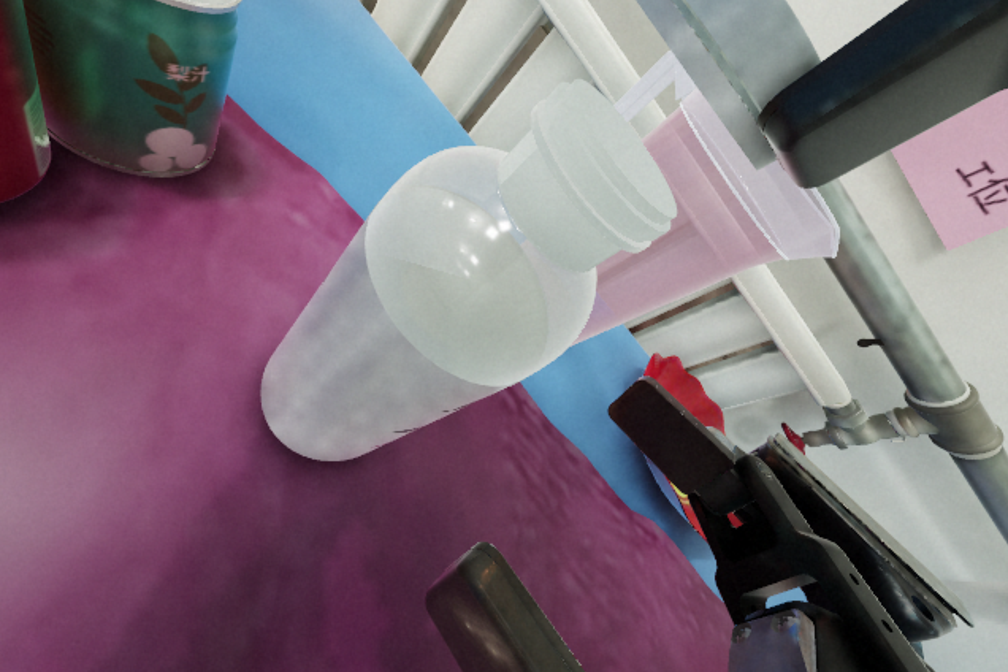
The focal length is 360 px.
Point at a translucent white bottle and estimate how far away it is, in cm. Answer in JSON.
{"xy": [446, 233], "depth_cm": 7.5}
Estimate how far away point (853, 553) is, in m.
0.114
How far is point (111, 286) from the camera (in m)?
0.148
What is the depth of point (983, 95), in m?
0.047
